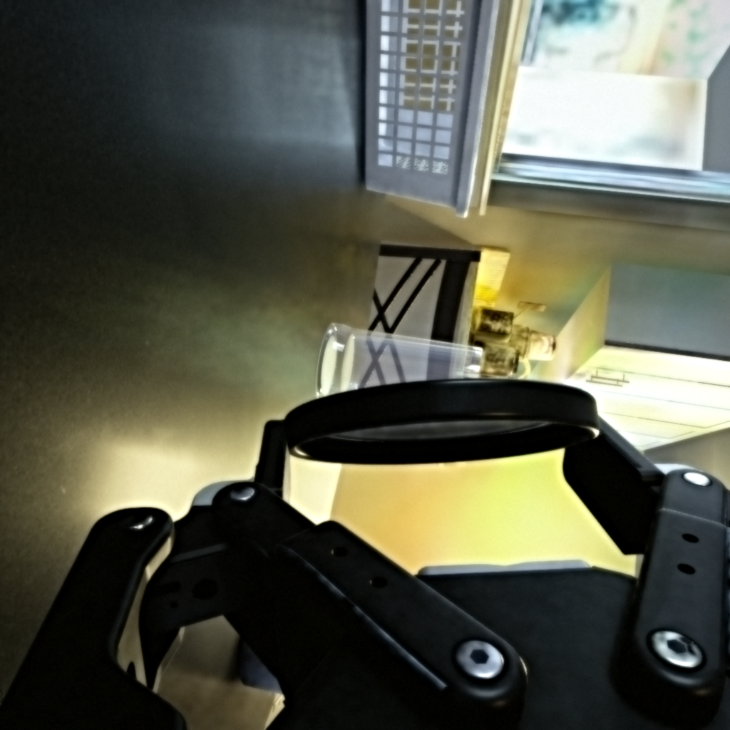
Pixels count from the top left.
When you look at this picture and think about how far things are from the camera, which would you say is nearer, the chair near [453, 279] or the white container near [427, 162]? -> The white container
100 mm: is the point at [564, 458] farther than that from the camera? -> Yes
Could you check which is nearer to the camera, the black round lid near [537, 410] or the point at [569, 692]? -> The point at [569, 692]
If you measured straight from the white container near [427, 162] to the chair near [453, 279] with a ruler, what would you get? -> About 593 mm
